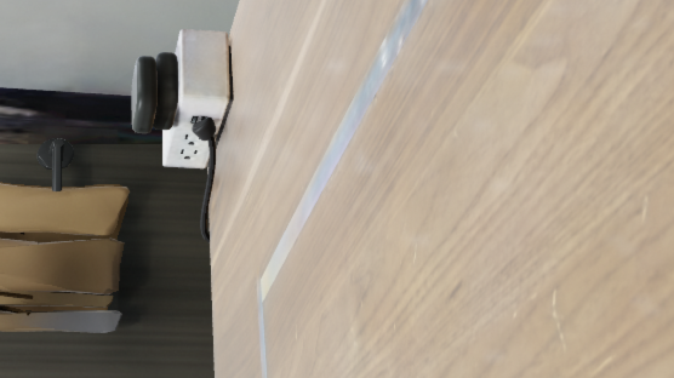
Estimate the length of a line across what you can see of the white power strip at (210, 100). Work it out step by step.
True size ≈ 4.9 cm
Endpoints: (178, 96), (231, 104)
Apparent size = √((231 − 178)² + (104 − 96)²) = 54 px
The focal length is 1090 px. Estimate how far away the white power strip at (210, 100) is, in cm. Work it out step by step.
Distance from the camera = focal length × true size / apparent size = 1090 × 4.9 / 54 = 98.9 cm
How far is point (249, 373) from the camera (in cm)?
83.4
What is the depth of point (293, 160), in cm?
71.4
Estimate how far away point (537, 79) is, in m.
0.364
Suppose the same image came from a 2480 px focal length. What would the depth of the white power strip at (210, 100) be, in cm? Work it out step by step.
Distance from the camera = focal length × true size / apparent size = 2480 × 4.9 / 54 = 225.0 cm
